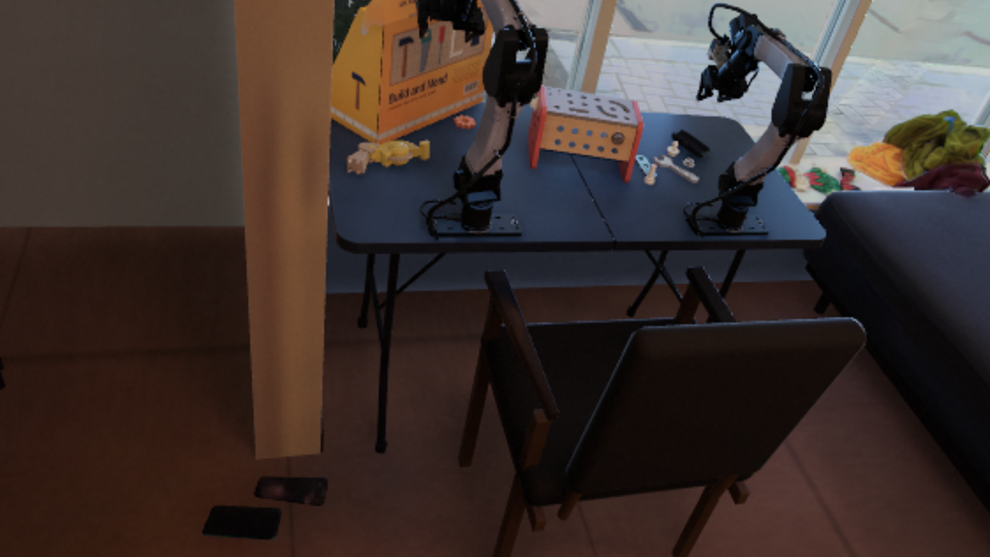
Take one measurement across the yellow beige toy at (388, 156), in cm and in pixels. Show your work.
Physical span ≈ 19.0 cm
Edge pixels: (347, 159), (429, 154)
Span in pixels = √((429 − 347)² + (159 − 154)²) = 82 px
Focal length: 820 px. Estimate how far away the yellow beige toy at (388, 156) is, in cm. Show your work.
Depth = focal length × physical span ÷ span in pixels = 820 × 19.0 ÷ 82 = 190.0 cm
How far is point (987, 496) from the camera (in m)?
2.250
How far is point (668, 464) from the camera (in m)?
1.521
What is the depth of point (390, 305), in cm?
191.7
